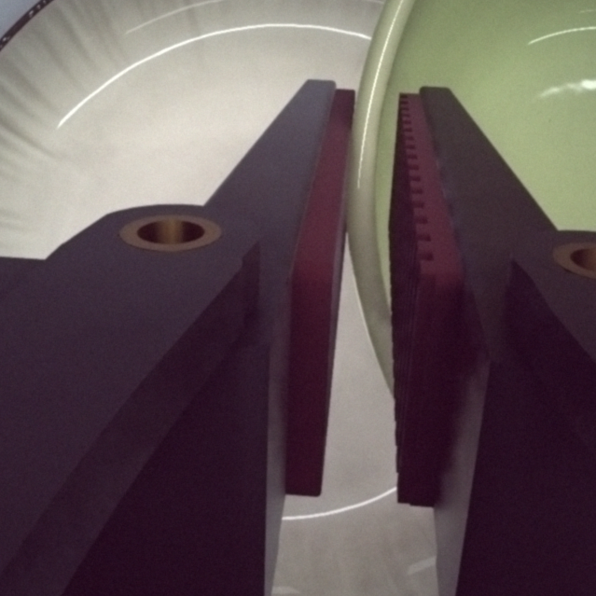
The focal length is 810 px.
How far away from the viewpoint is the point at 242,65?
0.222 meters

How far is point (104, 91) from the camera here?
214mm

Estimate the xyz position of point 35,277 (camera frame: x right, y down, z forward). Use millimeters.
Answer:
(-13, -1, 42)

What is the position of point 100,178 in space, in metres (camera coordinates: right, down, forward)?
(-0.053, -0.032, 0.217)

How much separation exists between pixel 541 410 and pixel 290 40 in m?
0.194

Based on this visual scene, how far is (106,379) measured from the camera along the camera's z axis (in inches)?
1.31

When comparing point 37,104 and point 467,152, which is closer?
point 467,152

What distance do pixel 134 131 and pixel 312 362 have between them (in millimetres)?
170

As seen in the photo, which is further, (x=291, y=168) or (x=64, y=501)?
(x=291, y=168)

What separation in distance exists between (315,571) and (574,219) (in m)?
0.118

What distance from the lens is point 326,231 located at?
6.6 centimetres

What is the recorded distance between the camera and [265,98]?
22.4 centimetres

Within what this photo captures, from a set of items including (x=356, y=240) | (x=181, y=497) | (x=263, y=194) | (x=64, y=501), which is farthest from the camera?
(x=356, y=240)

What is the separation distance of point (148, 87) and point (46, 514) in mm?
204

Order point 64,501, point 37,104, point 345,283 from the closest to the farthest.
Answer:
point 64,501, point 37,104, point 345,283

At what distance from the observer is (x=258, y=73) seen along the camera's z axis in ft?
0.731

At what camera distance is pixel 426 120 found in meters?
0.103

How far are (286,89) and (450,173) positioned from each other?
0.502 ft

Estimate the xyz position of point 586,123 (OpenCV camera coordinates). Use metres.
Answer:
(0.057, -0.034, 0.159)

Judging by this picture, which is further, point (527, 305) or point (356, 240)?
point (356, 240)

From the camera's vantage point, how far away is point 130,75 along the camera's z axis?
0.705 ft

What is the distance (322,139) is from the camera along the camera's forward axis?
9.2cm

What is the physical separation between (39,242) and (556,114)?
5.20 inches
